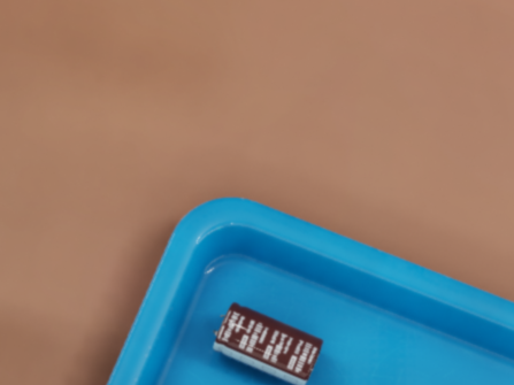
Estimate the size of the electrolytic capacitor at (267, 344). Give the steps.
Actual size ~ 6.1 cm
Edges: (221, 325), (314, 365)
Size in the image = sqrt((314 - 221)**2 + (365 - 325)**2) = 101 px
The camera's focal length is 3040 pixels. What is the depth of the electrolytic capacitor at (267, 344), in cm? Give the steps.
Distance from the camera = focal length * actual size / size in the image = 3040 * 6.1 / 101 = 183.6 cm
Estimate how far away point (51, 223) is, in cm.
189.6
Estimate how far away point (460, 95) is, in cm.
196.3
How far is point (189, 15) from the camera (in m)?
1.963
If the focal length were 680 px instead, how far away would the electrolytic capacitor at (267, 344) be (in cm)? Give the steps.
Distance from the camera = focal length * actual size / size in the image = 680 * 6.1 / 101 = 41.1 cm
